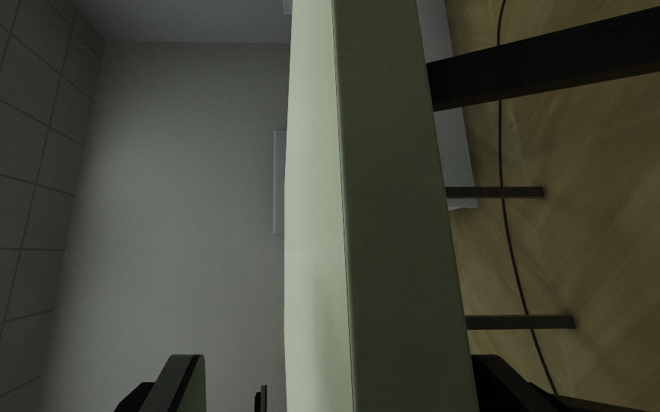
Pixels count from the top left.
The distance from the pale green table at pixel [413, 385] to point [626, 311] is 0.99 meters.
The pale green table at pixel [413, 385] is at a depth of 0.04 meters.
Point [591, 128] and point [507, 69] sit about 0.86 meters from each other.
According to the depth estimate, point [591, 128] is 0.82 meters from the camera.
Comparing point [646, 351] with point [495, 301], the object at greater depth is point [495, 301].
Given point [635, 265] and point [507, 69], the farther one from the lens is point [635, 265].
